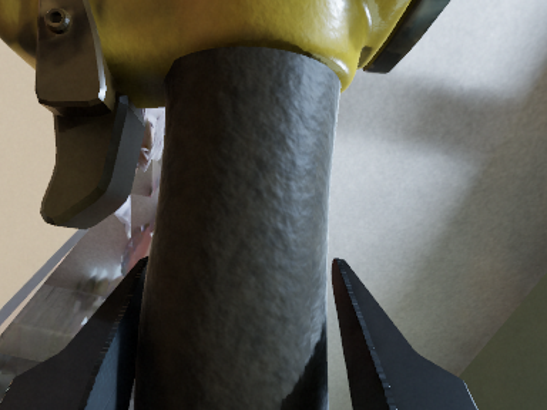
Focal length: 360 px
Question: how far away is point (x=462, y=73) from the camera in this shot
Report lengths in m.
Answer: 1.563

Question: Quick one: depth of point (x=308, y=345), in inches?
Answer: 2.6

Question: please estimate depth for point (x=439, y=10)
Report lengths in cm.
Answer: 7.8

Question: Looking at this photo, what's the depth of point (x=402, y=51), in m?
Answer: 0.093

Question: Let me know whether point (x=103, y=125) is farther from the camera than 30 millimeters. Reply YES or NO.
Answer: YES

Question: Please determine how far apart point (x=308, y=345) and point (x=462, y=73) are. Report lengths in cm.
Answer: 178.7

